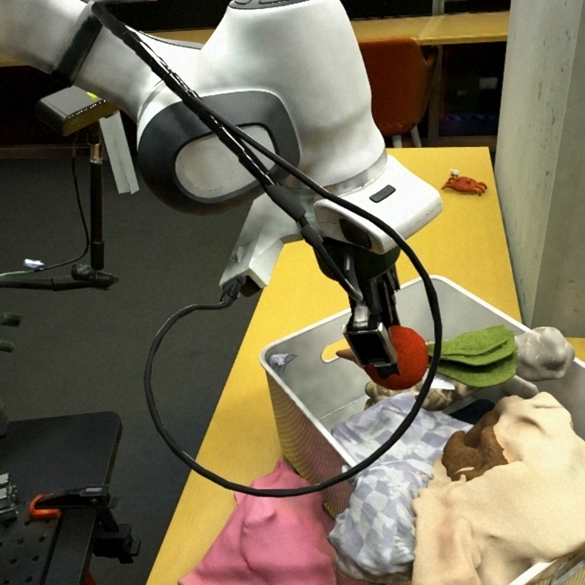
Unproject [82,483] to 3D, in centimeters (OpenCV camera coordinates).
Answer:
(-27.5, 25.0, 79.7)

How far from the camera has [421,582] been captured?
0.472 metres

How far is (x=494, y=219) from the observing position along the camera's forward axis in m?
1.282

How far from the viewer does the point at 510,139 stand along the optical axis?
4.254 feet

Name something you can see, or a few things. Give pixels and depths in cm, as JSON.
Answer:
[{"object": "small orange toy", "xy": [463, 186], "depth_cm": 138.4}, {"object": "turnip plushie", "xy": [463, 358], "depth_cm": 59.3}]

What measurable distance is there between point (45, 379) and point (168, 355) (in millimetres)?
431

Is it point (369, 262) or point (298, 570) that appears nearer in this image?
point (369, 262)

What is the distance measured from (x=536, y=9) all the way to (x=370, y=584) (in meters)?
0.942

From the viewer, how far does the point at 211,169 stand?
16.35 inches

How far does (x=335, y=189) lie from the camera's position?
1.487 feet

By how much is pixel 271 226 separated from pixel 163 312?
194.5 centimetres

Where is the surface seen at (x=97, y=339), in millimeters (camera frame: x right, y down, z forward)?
(-735, 177, 2287)

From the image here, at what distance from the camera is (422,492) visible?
21.66 inches

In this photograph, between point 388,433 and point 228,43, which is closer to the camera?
point 228,43

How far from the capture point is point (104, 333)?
7.599 feet

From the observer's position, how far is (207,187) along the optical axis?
16.64 inches

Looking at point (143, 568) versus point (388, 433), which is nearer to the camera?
point (388, 433)

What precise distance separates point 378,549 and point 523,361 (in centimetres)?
27.9
